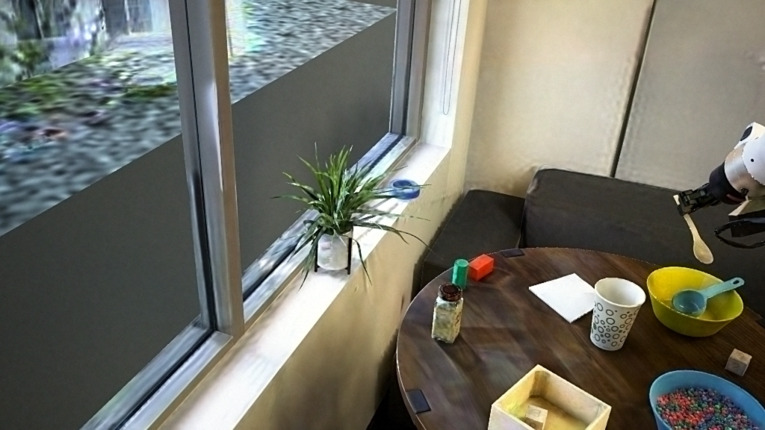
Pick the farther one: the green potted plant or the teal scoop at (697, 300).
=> The green potted plant
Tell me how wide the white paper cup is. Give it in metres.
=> 0.07 meters
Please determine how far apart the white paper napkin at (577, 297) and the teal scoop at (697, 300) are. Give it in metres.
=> 0.23 meters
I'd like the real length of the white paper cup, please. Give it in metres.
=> 0.13 meters
